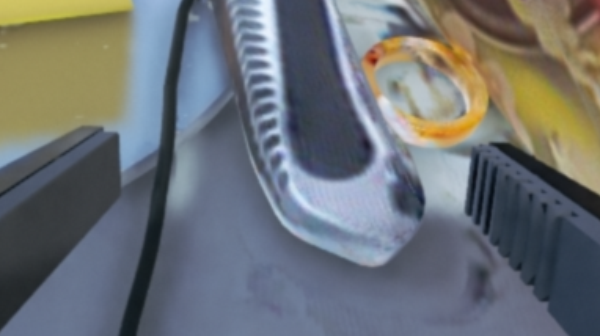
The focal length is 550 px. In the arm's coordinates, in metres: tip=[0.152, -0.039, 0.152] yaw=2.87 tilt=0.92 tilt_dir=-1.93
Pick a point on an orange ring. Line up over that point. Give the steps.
Orange ring: at (417, 46)
Spot straight below the gripper: (262, 299)
Offset right in the picture ≈ 0.050 m
Offset up in the picture ≈ 0.097 m
Picture right, in the arm's axes = (cos(yaw), sin(yaw)) = (cos(2.87), sin(2.87)) = (-0.963, 0.268)
Picture up, in the arm's axes = (-sin(yaw), cos(yaw)) = (-0.268, -0.963)
Move = offset right · picture right + offset up · picture up = 0.050 · (-0.963, 0.268) + 0.097 · (-0.268, -0.963) = (-0.074, -0.080) m
New position = tip + move = (0.152, -0.039) + (-0.074, -0.080) = (0.078, -0.119) m
Distance to move = √((-0.074)² + (-0.080)²) = 0.109 m
Lined up before moving (within 0.02 m)? 0.109 ≥ 0.02, so no
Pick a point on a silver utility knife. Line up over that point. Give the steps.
Silver utility knife: at (294, 62)
Spot straight below the gripper: (262, 299)
Offset right in the picture ≈ 0.003 m
Offset up in the picture ≈ 0.065 m
Picture right, in the arm's axes = (cos(yaw), sin(yaw)) = (cos(2.87), sin(2.87)) = (-0.963, 0.268)
Picture up, in the arm's axes = (-sin(yaw), cos(yaw)) = (-0.268, -0.963)
Move = offset right · picture right + offset up · picture up = 0.003 · (-0.963, 0.268) + 0.065 · (-0.268, -0.963) = (-0.020, -0.062) m
New position = tip + move = (0.152, -0.039) + (-0.020, -0.062) = (0.132, -0.101) m
Distance to move = √((-0.020)² + (-0.062)²) = 0.065 m
Lined up before moving (within 0.02 m)? 0.065 ≥ 0.02, so no
